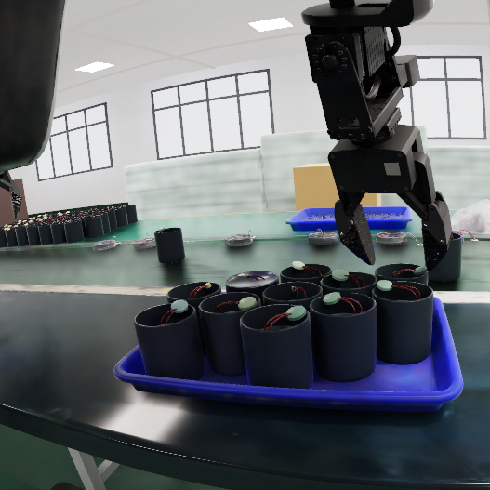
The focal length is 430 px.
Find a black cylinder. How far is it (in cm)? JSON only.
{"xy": [269, 337], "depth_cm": 35.7}
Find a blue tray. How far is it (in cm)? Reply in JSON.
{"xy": [387, 382], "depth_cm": 38.7}
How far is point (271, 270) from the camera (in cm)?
80.7
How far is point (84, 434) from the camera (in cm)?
34.8
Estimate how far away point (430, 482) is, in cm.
26.3
